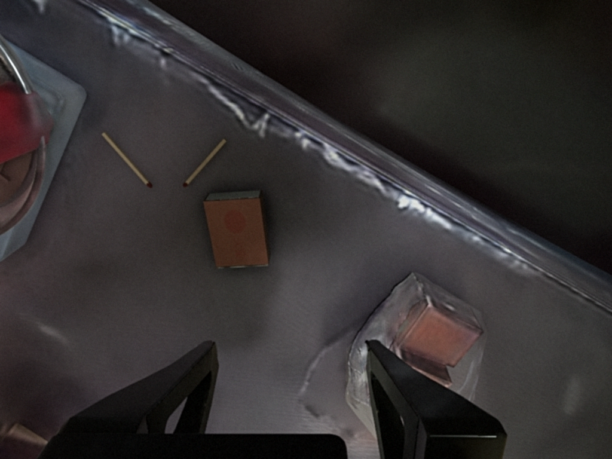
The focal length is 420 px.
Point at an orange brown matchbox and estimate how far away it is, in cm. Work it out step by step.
Position in the image: (242, 220)
Edges: (232, 191), (242, 267)
Apparent size = sqrt((242 - 232)**2 + (267 - 191)**2) = 77 px
True size ~ 5.0 cm
Depth = focal length * true size / apparent size = 420 * 5.0 / 77 = 27.3 cm
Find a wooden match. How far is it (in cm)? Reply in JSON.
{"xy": [120, 151], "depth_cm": 26.0}
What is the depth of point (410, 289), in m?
0.283
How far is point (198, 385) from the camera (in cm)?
16.2
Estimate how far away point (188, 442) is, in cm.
9.3
